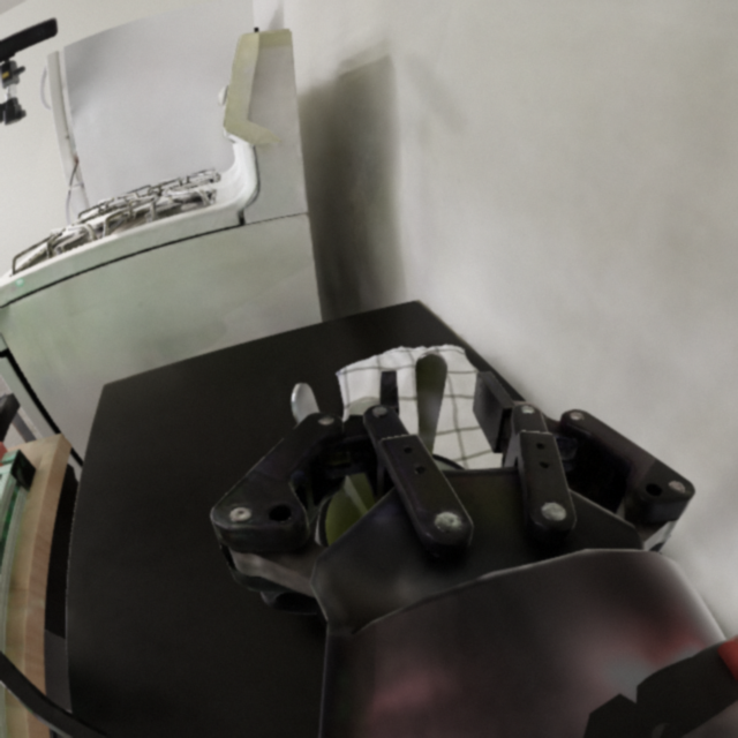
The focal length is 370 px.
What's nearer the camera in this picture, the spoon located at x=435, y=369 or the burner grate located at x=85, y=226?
The spoon.
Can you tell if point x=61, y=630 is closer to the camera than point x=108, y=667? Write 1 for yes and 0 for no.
0
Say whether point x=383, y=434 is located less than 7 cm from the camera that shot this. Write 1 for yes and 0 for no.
0
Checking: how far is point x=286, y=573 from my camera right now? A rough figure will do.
8 cm.
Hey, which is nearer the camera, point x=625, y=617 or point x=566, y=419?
Point x=625, y=617.
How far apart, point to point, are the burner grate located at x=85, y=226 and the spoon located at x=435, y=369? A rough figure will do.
65 cm.
